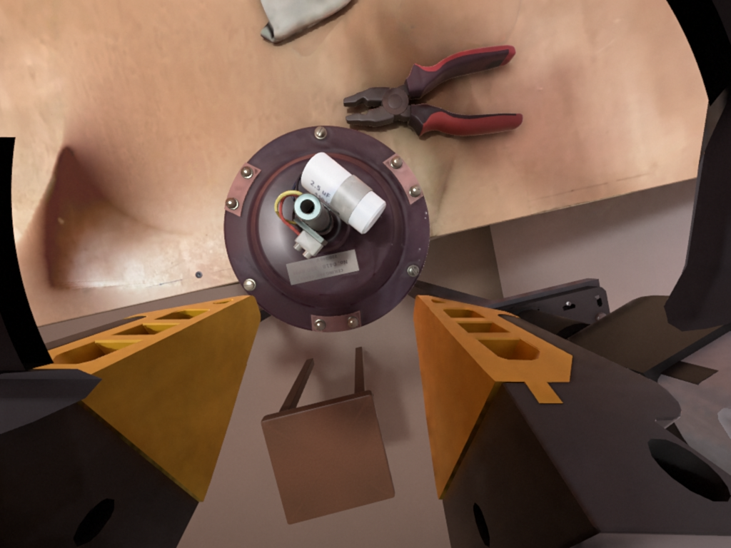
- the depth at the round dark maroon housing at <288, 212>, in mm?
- 167 millimetres
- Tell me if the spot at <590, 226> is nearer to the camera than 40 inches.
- yes
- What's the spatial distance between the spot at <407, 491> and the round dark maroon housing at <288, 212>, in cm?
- 153.9 centimetres
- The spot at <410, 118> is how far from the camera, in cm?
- 22.1 centimetres
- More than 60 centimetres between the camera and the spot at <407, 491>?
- yes
